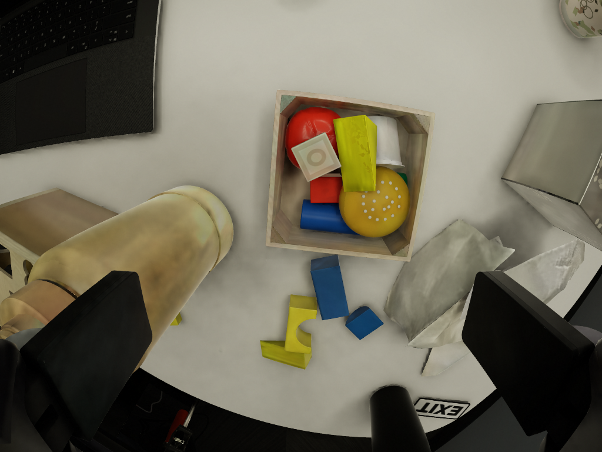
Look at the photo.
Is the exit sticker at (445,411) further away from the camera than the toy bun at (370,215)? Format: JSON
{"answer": true}
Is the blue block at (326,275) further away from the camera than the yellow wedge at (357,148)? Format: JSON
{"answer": true}
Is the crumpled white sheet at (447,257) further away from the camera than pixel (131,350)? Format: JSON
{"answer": true}
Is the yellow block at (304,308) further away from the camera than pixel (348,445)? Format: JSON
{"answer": false}
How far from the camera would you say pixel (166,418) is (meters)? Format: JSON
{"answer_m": 1.465}
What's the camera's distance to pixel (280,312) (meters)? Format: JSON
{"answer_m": 0.355}
